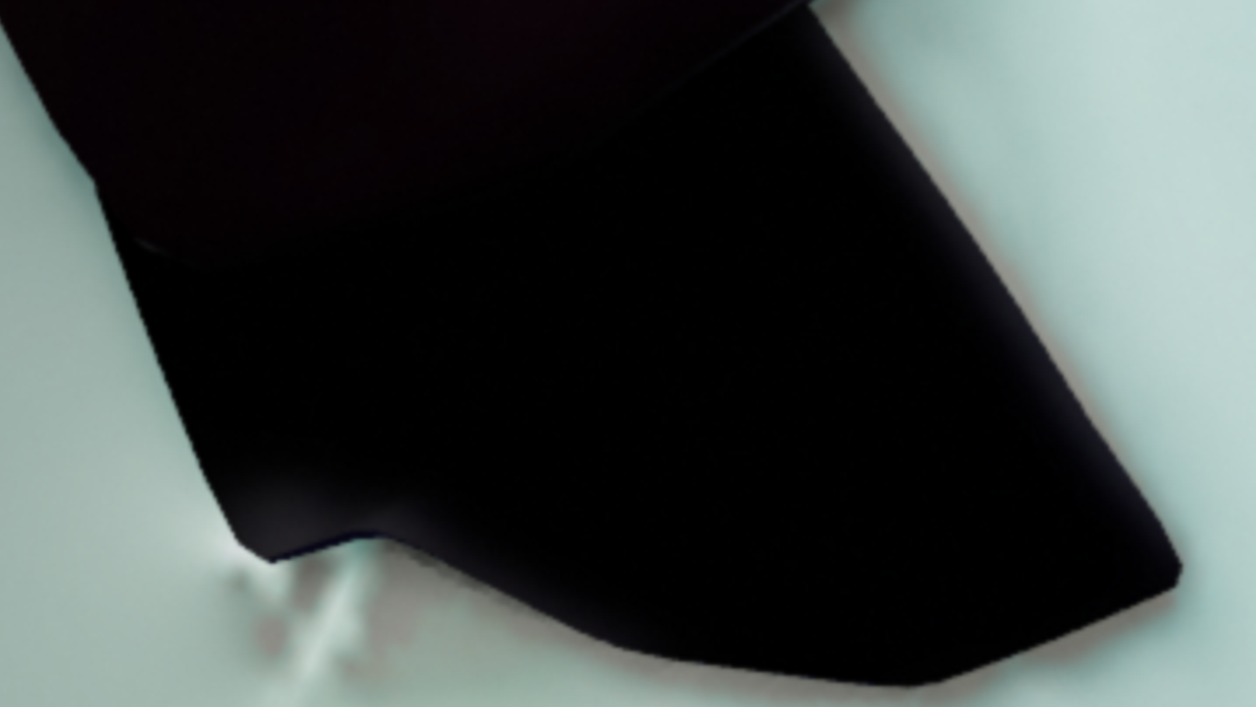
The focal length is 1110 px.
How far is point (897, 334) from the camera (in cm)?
13.7
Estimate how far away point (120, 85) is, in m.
0.154
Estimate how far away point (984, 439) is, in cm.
13.0
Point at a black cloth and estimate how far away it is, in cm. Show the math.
Pixel: (512, 414)
Edge pixels: (221, 512), (1017, 303)
Size in pixels = √((1017 - 221)² + (512 - 303)²) = 823 px
Real size ≈ 10.7 cm
Distance from the camera = focal length · real size / size in pixels = 1110 · 10.7 / 823 = 14.4 cm
